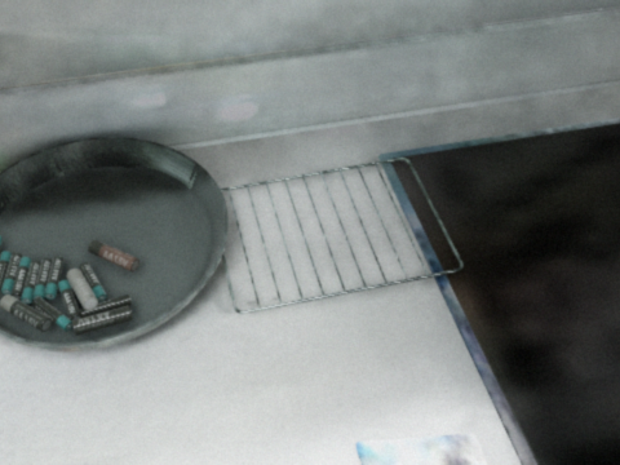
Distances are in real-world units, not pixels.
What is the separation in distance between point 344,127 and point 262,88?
11.4 centimetres

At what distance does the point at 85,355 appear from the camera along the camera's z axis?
623 millimetres

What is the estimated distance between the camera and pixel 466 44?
2.645 ft

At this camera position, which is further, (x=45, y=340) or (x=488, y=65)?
(x=488, y=65)

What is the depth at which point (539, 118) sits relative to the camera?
0.862m

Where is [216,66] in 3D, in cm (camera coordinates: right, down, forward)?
(-9.6, -16.9, 74.4)

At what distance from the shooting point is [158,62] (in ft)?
2.411

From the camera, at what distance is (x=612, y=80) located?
2.971ft

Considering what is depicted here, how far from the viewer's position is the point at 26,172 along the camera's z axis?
738 mm

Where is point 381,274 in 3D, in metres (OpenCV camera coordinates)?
(0.068, 0.040, 0.697)

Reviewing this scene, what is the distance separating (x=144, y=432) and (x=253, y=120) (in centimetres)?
37.0

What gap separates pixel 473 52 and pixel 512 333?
1.087 feet

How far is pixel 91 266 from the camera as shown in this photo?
684mm

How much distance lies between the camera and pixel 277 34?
0.747m

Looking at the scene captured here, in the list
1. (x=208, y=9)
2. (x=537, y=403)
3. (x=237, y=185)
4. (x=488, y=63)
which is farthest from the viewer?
(x=488, y=63)

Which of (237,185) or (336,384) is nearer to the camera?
(336,384)

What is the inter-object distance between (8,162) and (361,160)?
1.236ft
